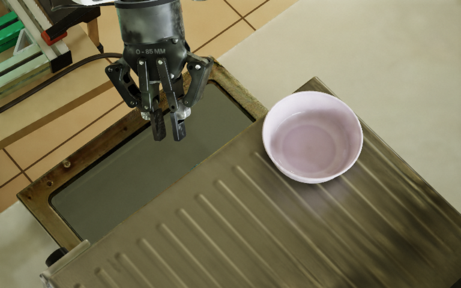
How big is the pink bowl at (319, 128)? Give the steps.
Physical size ~ 11.2 cm
Edge pixels: (269, 157), (355, 114)
Size in the image = sqrt((355 - 269)**2 + (157 - 114)**2) = 96 px
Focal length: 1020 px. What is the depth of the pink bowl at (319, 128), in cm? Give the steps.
Distance = focal length * physical size / size in the image = 1020 * 11.2 / 96 = 119.0 cm
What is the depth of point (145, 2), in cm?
115.2
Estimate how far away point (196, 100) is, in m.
1.207
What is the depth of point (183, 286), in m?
1.132
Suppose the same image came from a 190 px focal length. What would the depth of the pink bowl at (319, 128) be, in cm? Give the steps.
Distance = focal length * physical size / size in the image = 190 * 11.2 / 96 = 22.2 cm
